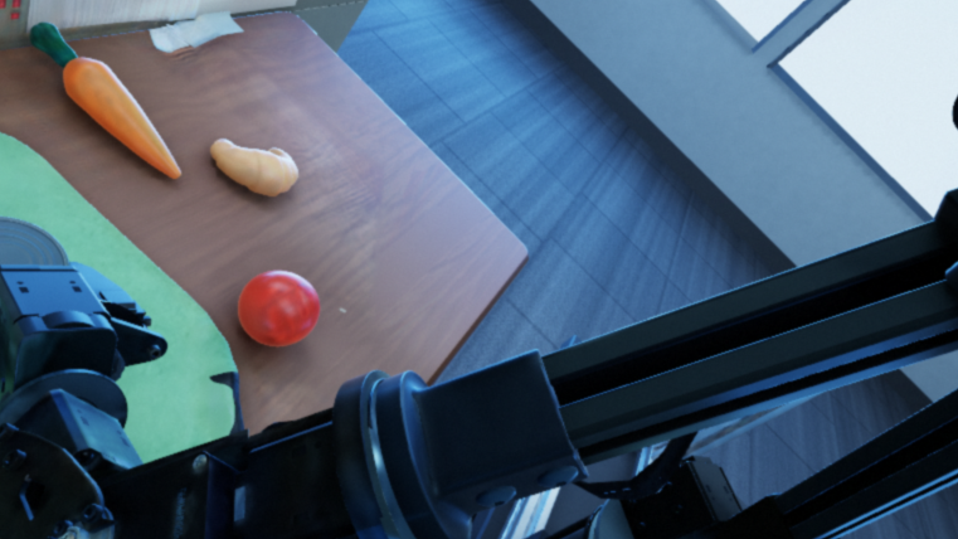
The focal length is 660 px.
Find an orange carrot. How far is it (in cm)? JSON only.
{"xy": [144, 139], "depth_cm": 41.2}
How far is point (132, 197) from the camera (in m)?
0.401
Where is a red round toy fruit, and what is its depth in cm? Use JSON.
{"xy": [281, 296], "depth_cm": 36.6}
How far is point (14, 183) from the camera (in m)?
0.356
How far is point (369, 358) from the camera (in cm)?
43.8
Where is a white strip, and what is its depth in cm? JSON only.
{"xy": [173, 38], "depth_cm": 51.6}
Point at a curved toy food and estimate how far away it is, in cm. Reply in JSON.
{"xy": [254, 175], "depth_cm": 45.3}
